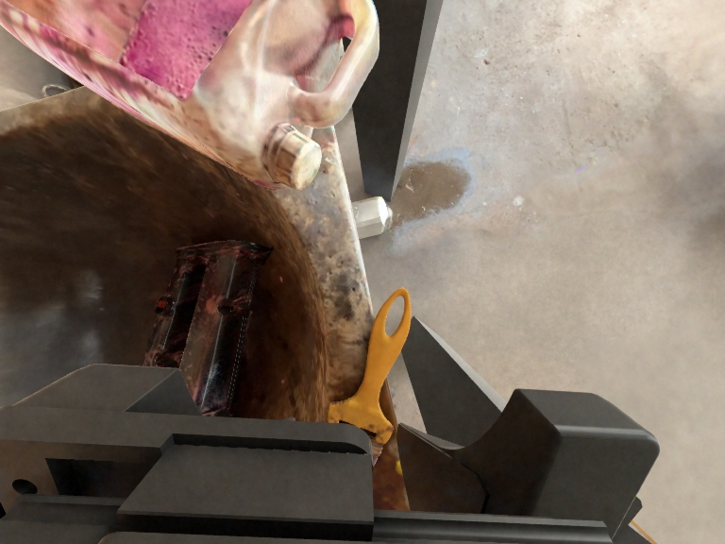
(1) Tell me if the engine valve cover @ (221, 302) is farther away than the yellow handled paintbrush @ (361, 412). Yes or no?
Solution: Yes
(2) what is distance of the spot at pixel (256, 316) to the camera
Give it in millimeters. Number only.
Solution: 570
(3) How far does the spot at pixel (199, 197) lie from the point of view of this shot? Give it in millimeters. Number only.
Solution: 426
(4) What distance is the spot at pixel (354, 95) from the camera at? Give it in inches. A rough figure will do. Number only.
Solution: 8
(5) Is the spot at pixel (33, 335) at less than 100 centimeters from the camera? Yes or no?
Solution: Yes
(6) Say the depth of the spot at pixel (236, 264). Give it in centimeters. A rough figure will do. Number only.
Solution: 41
